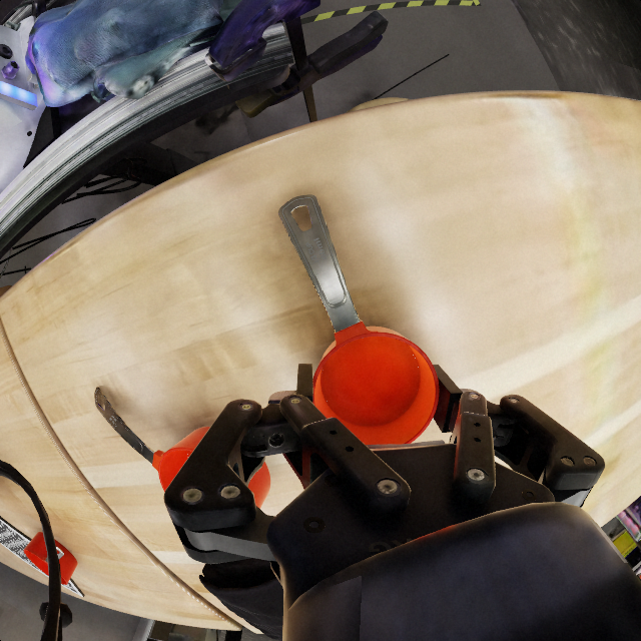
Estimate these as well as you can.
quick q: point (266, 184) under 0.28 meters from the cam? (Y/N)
Y.
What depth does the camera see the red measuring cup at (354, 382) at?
Depth: 0.174 meters.
